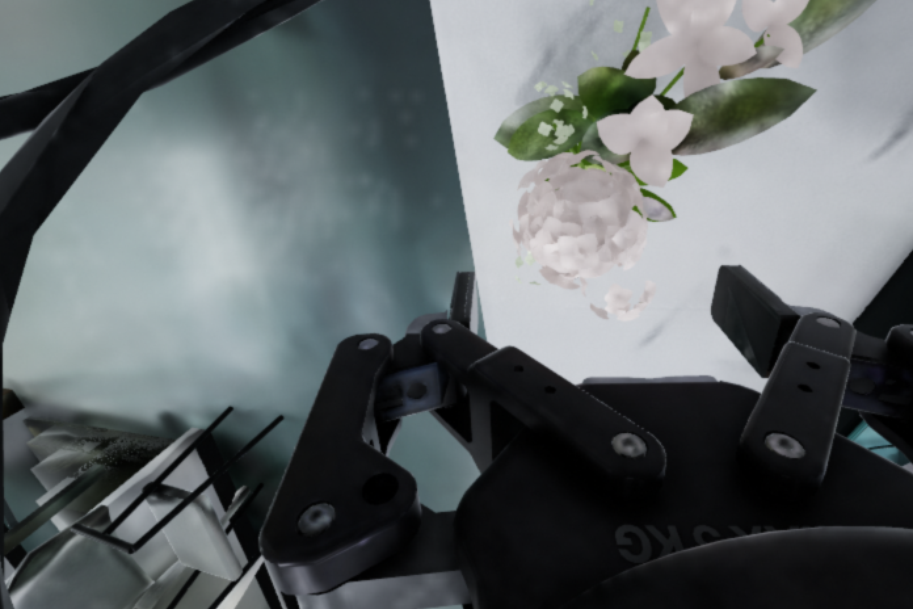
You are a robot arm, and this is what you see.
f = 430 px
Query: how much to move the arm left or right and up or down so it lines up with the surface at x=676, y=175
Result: right by 8.1 cm, then up by 1.1 cm
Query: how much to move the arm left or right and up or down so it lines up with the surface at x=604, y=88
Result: right by 2.6 cm, then up by 6.4 cm
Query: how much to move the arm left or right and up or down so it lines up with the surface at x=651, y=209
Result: right by 4.3 cm, then up by 0.9 cm
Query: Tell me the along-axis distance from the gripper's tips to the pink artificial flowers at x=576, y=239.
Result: ~3.8 cm
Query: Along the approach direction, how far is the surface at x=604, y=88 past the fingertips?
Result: ~12.6 cm
